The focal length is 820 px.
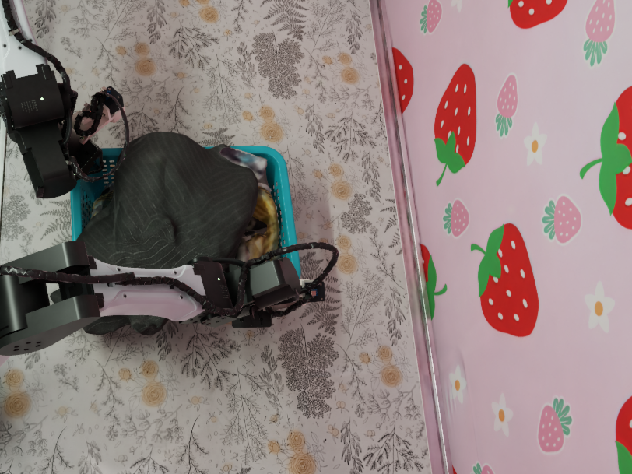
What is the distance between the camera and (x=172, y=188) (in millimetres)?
1257

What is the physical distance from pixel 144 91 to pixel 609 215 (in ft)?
2.883

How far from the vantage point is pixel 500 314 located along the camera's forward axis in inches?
50.24

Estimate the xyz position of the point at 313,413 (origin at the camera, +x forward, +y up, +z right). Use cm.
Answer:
(137.4, -29.2, -0.4)

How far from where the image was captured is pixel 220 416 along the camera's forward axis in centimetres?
133.4

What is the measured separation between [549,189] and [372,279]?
43.4 centimetres

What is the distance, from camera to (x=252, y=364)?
1378mm

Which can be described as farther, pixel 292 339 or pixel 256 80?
pixel 256 80

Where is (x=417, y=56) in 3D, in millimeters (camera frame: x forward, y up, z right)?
(1607, 355, 200)

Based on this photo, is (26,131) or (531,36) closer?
(26,131)

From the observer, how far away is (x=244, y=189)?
1.325 meters

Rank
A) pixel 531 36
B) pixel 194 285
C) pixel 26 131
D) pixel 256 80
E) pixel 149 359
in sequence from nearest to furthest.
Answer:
pixel 194 285 → pixel 26 131 → pixel 531 36 → pixel 149 359 → pixel 256 80

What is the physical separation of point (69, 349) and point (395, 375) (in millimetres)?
543

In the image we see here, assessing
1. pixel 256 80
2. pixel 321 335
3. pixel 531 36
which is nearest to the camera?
pixel 531 36

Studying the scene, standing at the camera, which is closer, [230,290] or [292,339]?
[230,290]

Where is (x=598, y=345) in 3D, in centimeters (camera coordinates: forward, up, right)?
(103.1, -13.7, 35.5)

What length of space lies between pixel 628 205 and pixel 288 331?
64.0 centimetres

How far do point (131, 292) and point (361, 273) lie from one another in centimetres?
60.4

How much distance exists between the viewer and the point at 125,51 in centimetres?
153.8

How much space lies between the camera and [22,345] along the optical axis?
921 mm

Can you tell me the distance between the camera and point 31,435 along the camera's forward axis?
125.1cm

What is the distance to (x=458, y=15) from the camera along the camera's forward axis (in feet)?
4.722

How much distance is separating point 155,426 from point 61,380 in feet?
0.525
